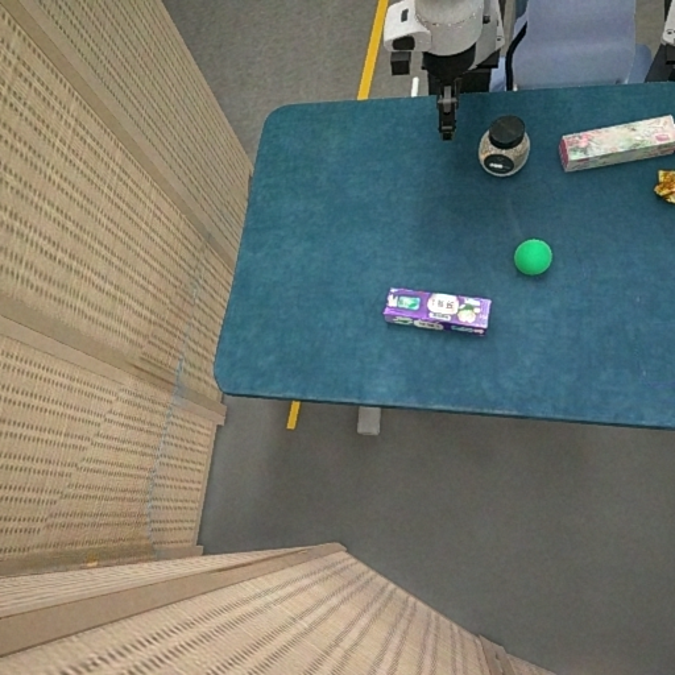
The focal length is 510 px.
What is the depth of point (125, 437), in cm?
125.4
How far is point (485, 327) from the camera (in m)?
0.899
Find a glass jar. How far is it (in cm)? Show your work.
Position in the image: (512, 160)
Endpoints: (478, 152), (528, 154)
Span in pixels = sqrt((528 - 478)^2 + (154 - 152)^2) = 50 px
Physical span ≈ 9.3 cm
Depth = focal length * physical span / span in pixels = 510 * 9.3 / 50 = 94.9 cm
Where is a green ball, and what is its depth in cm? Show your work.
Position in the image: (534, 253)
Endpoints: (514, 257), (550, 257)
Span in pixels = 550 - 514 = 36 px
Physical span ≈ 6.2 cm
Depth = focal length * physical span / span in pixels = 510 * 6.2 / 36 = 87.8 cm
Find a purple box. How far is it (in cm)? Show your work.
Position in the image: (408, 302)
Endpoints: (386, 303), (487, 318)
Span in pixels = sqrt((487 - 386)^2 + (318 - 303)^2) = 102 px
Physical span ≈ 18.3 cm
Depth = focal length * physical span / span in pixels = 510 * 18.3 / 102 = 91.5 cm
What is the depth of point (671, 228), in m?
0.937
